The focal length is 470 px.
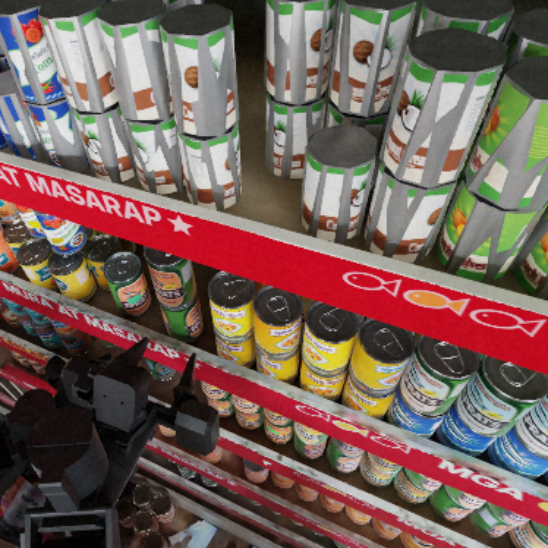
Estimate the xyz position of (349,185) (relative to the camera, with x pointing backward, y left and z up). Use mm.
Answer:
(-357, -54, 67)

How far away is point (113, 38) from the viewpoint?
316mm

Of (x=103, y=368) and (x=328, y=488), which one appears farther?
(x=328, y=488)

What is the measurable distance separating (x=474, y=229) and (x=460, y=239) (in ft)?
0.050

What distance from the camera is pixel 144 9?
321mm

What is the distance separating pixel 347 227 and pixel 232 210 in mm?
106

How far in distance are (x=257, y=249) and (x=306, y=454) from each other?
1.824 feet

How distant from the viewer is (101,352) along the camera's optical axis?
950mm

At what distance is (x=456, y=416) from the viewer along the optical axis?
0.549 meters

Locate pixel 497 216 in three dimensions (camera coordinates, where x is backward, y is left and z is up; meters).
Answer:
(-0.334, -0.143, 0.040)

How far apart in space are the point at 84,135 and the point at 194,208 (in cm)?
13.1

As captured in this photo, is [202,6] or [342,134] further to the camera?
[342,134]

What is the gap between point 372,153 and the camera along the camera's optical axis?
1.162 feet

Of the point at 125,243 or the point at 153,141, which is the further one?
the point at 125,243

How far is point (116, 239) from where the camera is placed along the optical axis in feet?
2.220

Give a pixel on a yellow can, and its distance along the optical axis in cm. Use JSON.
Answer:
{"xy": [283, 328], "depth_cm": 51.3}

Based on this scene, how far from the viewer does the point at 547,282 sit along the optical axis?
364mm

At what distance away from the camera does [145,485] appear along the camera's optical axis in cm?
158.7
